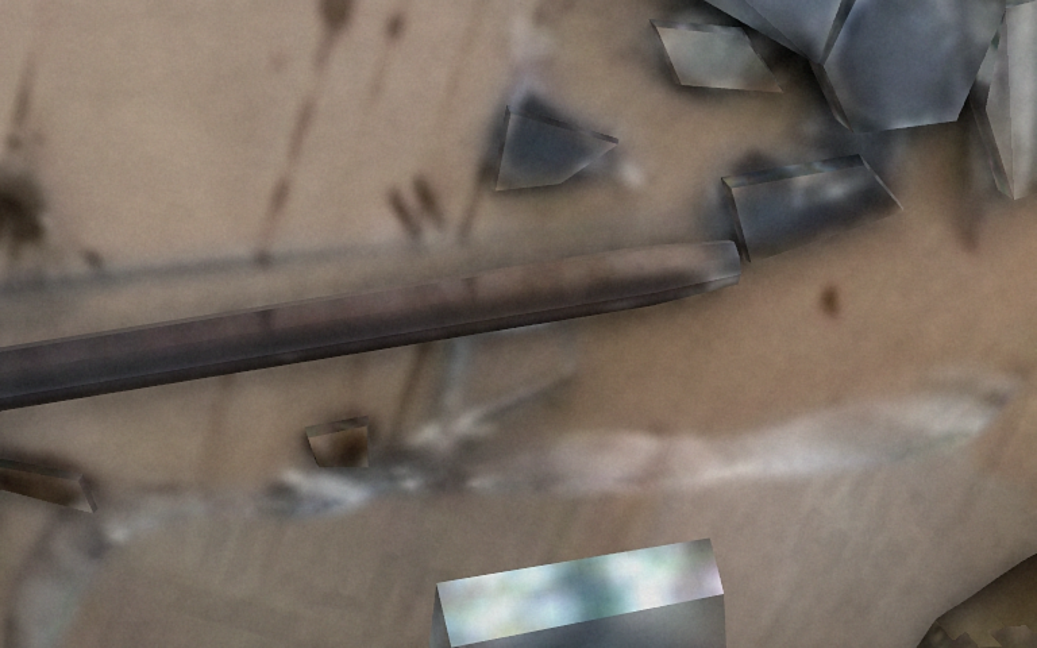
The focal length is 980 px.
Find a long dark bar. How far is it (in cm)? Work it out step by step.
Position in the image: (176, 340)
Edge pixels: (362, 290), (372, 350)
Size in the image = sqrt((372 - 362)^2 + (350 - 290)^2) = 61 px
Actual size ≈ 1.5 cm
Distance = focal length * actual size / size in the image = 980 * 1.5 / 61 = 24.1 cm
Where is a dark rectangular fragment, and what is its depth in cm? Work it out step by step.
Position in the image: (849, 197)
Edge pixels: (733, 221), (876, 173)
Size in the image = sqrt((876 - 733)^2 + (221 - 173)^2) = 151 px
Actual size ≈ 3.8 cm
Distance = focal length * actual size / size in the image = 980 * 3.8 / 151 = 24.7 cm
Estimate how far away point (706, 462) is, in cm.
27.9
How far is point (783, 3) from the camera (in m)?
0.233
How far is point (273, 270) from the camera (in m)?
0.262
